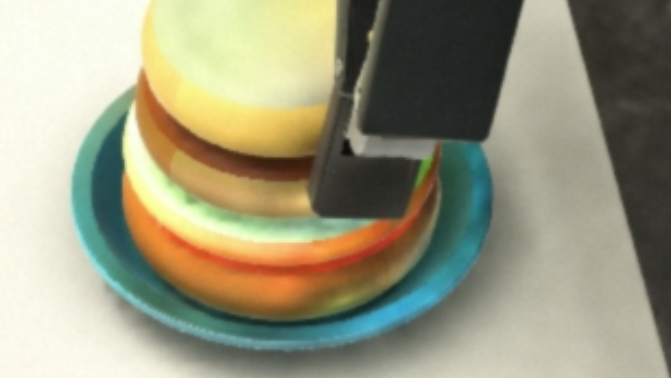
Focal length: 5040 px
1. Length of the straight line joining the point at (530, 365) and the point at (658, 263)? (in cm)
115.3
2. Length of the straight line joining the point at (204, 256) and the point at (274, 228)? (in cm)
1.9
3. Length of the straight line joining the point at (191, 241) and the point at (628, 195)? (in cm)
120.4
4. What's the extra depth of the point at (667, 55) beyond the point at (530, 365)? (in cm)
124.9
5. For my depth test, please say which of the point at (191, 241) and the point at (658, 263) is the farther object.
point at (658, 263)
